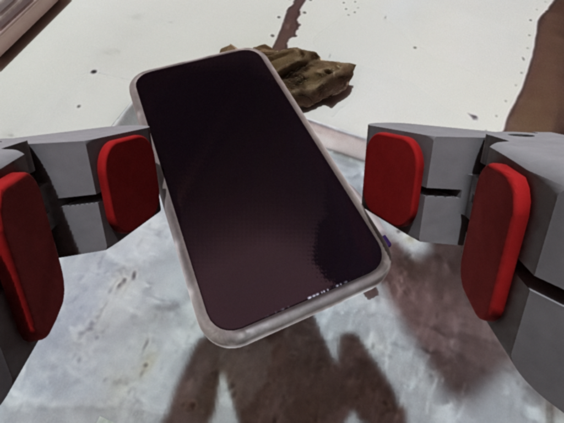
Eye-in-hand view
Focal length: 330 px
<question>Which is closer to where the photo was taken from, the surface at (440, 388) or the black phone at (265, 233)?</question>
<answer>The black phone at (265, 233)</answer>
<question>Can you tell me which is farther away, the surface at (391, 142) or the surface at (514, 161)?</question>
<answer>The surface at (391, 142)</answer>
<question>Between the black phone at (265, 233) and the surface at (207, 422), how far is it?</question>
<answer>Approx. 192 mm</answer>
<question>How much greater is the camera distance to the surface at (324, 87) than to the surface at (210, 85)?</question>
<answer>Approx. 195 mm</answer>
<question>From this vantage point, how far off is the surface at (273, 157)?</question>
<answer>Approx. 149 mm</answer>
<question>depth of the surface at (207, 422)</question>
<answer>Approx. 243 mm</answer>
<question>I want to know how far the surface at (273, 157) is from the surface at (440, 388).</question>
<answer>Approx. 239 mm</answer>
